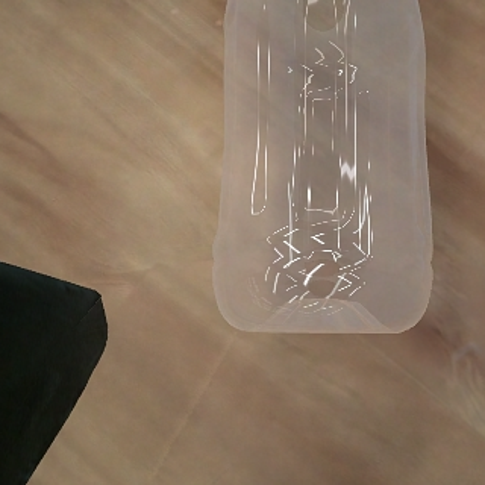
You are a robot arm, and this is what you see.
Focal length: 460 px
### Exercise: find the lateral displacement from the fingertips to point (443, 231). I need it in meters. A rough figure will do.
Roughly 0.05 meters right for point (443, 231).

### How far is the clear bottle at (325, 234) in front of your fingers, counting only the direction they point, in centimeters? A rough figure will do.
1 centimeter from the fingertips.

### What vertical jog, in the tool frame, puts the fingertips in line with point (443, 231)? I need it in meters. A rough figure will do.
Move the gripper 0.02 meters down.

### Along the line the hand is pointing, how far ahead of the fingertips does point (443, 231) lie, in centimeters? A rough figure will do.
About 6 centimeters along the axis.

